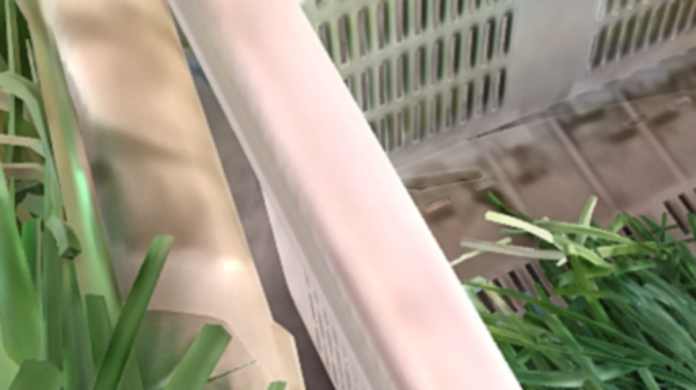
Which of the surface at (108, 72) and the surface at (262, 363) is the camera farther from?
surface at (108, 72)
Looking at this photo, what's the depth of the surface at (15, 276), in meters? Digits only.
0.182
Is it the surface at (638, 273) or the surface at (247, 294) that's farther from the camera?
surface at (638, 273)
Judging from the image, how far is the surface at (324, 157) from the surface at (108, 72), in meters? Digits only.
0.052
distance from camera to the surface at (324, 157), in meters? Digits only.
0.222
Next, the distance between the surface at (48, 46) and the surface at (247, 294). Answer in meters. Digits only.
0.081
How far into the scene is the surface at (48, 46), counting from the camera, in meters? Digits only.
0.231
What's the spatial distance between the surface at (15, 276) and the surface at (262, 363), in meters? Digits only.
0.048
